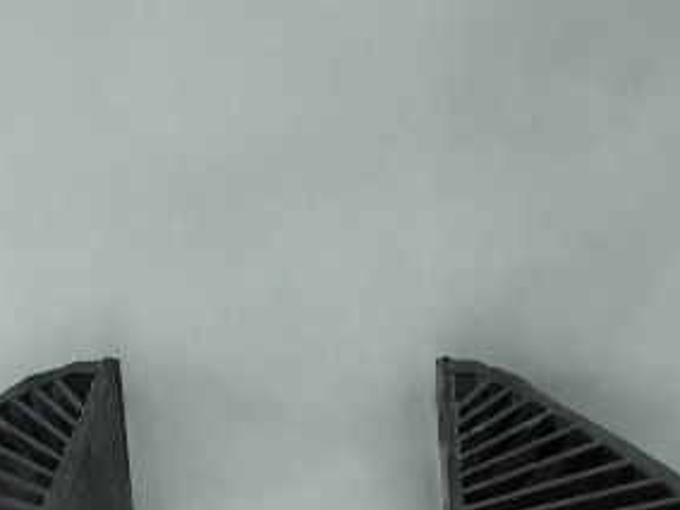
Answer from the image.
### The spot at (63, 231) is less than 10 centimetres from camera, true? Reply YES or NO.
NO

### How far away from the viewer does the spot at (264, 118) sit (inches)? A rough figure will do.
About 7 inches.

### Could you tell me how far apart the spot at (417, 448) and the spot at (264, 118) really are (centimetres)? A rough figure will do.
About 4 centimetres, straight-line.

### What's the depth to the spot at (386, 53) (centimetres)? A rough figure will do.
I'd say 16 centimetres.

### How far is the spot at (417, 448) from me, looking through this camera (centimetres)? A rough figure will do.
18 centimetres from the camera.

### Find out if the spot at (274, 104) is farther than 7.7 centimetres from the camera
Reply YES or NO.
YES

